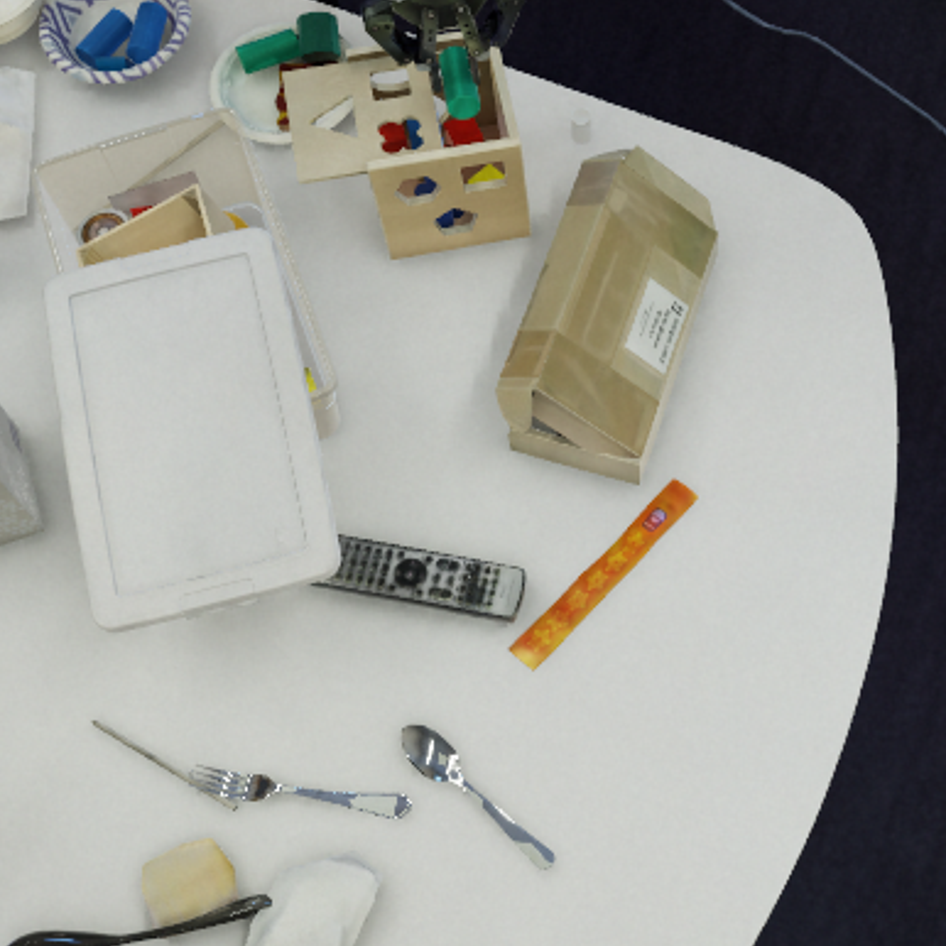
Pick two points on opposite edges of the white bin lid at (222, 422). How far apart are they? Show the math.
True span ≈ 20.7 cm
Edges: (63, 454), (310, 405)
Apparent span = √((310 - 63)² + (454 - 405)²) = 252 px
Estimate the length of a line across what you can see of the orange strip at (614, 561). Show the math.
True span ≈ 22.0 cm
Edges: (519, 661), (687, 487)
Apparent span = √((687 - 519)² + (661 - 487)²) = 242 px
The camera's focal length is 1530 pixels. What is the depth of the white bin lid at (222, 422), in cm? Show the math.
Distance from the camera = focal length · true span / apparent span = 1530 · 20.7 / 252 = 125.7 cm
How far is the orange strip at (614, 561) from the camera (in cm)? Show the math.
Distance from the camera = focal length · true span / apparent span = 1530 · 22.0 / 242 = 139.1 cm
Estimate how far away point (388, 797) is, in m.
1.28
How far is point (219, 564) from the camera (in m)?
1.24
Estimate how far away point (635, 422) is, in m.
1.36
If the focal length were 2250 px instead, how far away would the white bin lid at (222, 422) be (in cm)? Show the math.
Distance from the camera = focal length · true span / apparent span = 2250 · 20.7 / 252 = 184.8 cm
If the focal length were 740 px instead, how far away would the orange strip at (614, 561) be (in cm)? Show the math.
Distance from the camera = focal length · true span / apparent span = 740 · 22.0 / 242 = 67.3 cm
